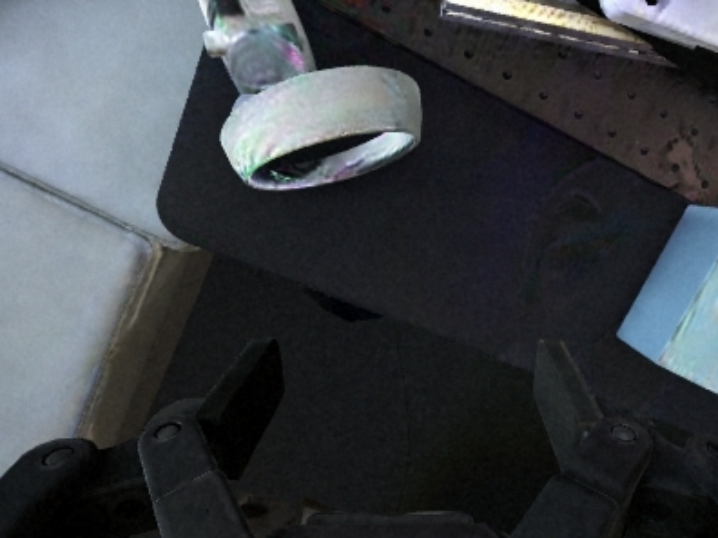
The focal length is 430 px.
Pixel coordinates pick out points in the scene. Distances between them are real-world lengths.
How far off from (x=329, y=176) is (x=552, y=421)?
7.66 inches

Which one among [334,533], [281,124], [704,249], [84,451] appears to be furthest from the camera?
[704,249]

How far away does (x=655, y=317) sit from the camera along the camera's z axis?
0.830ft

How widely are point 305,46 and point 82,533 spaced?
8.47 inches

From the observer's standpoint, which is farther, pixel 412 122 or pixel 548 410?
pixel 412 122

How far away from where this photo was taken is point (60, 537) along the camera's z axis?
4.10 inches

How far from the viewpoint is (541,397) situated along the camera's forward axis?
0.121 metres

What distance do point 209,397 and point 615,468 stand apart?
94 millimetres

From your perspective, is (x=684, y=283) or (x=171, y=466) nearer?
(x=171, y=466)

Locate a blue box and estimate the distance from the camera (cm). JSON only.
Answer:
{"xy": [717, 269], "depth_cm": 22.4}

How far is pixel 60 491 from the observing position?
0.090m

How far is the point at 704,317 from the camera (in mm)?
230

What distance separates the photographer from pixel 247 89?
22.8 centimetres

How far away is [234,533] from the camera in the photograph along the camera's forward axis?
0.069 m

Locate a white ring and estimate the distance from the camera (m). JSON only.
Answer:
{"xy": [341, 100], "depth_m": 0.181}

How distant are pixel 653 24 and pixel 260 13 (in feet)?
0.617

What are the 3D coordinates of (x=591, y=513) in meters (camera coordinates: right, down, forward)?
(0.038, 0.040, 0.063)

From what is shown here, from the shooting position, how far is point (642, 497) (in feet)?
0.254

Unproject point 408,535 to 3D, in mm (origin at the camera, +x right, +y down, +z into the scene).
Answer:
(9, 46, 71)
